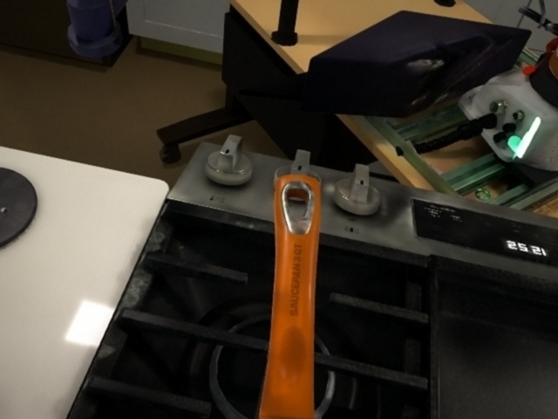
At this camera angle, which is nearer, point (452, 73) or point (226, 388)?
point (226, 388)

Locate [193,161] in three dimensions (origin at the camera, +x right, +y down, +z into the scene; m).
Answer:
(-0.097, -0.054, 0.606)

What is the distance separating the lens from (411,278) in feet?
1.682

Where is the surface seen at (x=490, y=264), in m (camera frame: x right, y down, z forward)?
(0.209, 0.055, 0.534)

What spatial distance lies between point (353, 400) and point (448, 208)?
25.8cm

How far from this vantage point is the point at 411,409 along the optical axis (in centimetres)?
42.9

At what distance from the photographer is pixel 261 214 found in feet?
1.780

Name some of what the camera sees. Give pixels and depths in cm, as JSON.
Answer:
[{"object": "range knob", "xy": [231, 160], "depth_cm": 55.5}, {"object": "large saucepan", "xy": [302, 242], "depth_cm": 28.9}]

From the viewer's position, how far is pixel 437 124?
94.5 centimetres

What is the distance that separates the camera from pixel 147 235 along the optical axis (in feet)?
1.706

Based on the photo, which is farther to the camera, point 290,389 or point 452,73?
point 452,73

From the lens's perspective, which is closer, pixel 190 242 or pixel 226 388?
pixel 226 388

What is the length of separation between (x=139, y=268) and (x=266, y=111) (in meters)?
0.842

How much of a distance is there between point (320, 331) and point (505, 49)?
70.7cm

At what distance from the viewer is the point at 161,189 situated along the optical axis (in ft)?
1.835

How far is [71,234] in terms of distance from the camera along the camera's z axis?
0.510m

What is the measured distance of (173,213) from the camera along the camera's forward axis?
1.673 feet

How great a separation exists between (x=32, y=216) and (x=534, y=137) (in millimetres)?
729
